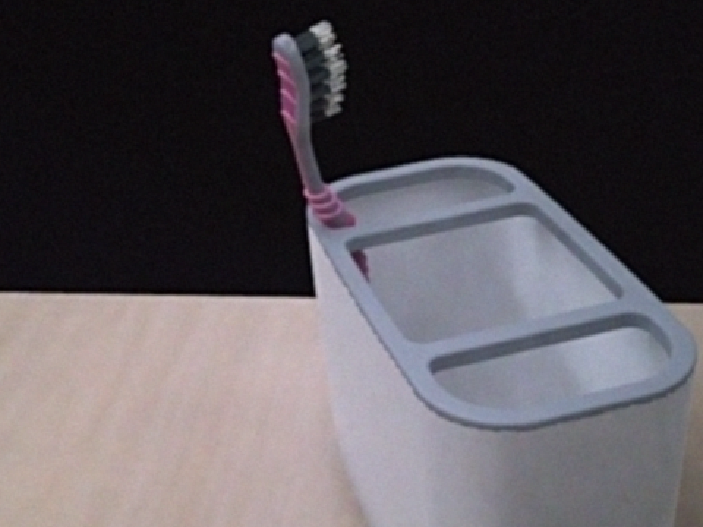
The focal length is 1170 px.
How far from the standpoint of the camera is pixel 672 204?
149.1 centimetres

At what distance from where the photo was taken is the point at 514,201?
15.57 inches

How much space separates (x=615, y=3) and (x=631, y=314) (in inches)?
46.01

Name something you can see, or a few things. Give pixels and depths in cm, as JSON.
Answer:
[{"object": "pink toothbrush", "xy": [302, 66], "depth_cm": 34.7}, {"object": "white toothbrush holder", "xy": [571, 441], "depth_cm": 30.0}]

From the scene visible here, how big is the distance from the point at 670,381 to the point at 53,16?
1.365m

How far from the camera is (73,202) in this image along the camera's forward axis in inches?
62.06

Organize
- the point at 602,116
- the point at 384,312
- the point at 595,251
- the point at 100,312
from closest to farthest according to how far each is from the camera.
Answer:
the point at 384,312 < the point at 595,251 < the point at 100,312 < the point at 602,116

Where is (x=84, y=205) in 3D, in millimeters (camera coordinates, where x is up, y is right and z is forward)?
(79, -365, 1576)

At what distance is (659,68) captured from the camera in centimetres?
145.8

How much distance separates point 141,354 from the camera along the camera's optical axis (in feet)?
1.747

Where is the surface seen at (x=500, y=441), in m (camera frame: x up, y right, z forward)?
(-0.045, 0.037, 0.296)

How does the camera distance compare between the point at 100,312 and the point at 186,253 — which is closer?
the point at 100,312

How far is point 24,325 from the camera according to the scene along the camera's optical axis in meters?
0.562

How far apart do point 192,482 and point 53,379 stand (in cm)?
10.5

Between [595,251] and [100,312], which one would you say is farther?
[100,312]

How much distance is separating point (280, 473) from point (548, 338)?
162 millimetres

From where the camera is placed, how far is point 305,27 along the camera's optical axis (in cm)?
149.4

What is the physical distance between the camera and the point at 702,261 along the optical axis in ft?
4.928
